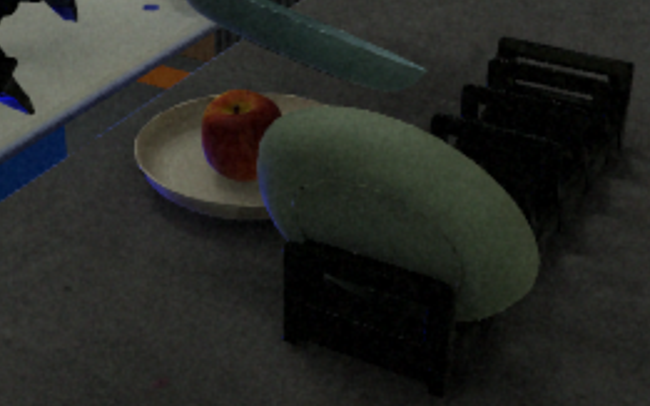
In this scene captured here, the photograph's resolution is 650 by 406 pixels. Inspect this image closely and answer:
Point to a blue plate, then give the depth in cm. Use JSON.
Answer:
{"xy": [369, 58], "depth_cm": 85.2}

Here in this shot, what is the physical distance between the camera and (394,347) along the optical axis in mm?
838

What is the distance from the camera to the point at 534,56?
1.12 m

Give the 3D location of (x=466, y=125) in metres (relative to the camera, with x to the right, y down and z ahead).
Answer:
(0.110, -0.061, 0.999)

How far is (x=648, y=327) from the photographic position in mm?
905

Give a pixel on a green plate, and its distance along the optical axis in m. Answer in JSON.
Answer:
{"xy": [454, 225], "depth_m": 0.758}

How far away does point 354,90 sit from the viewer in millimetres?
1214

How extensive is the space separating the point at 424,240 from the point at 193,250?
24.7 cm

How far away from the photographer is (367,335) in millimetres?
845

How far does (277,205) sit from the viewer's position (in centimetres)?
83.5

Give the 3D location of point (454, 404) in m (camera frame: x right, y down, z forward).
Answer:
(0.081, 0.128, 0.828)

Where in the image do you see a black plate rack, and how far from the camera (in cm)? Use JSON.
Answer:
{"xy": [546, 133], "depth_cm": 112.5}

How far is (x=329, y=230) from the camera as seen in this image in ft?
2.72

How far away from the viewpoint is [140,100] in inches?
112.19
